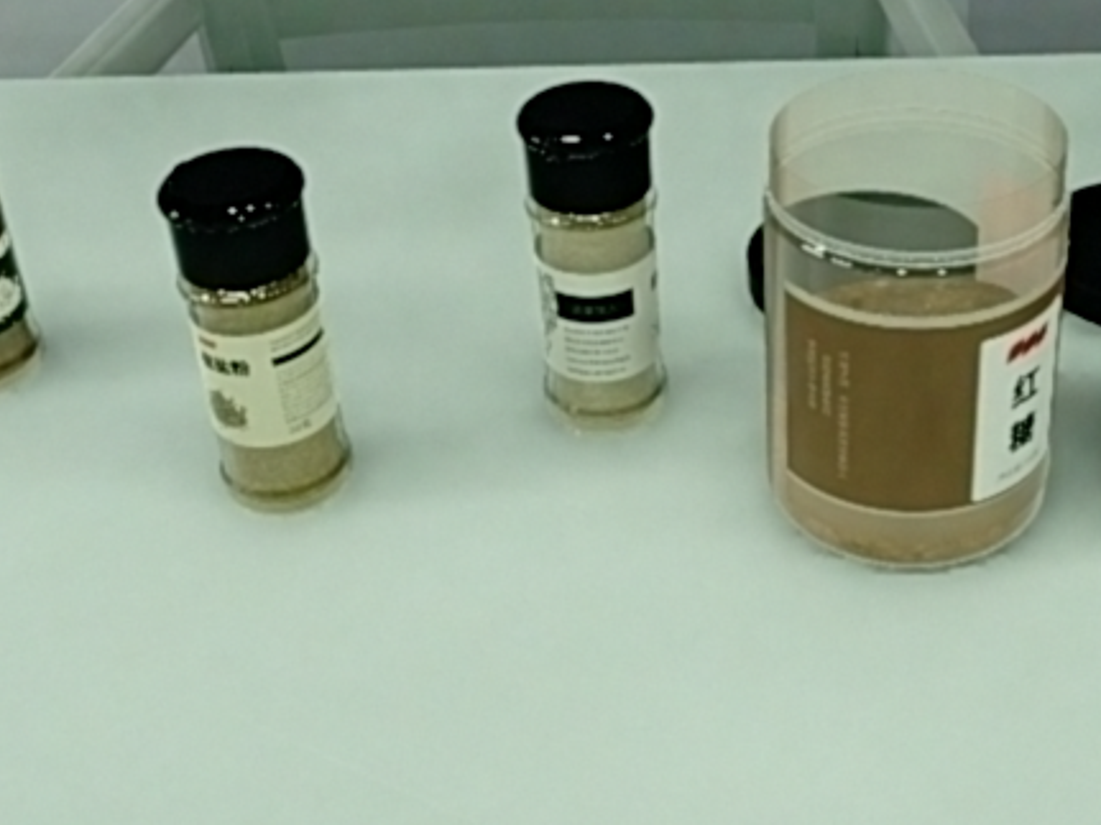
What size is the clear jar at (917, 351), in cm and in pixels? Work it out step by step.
Physical size: about 14.1 cm
Edges: (917, 69), (917, 566)
Size in the image = 566 - 69 = 497 px
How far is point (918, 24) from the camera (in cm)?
101.6
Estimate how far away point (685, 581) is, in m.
0.50
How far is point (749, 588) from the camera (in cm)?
49.2
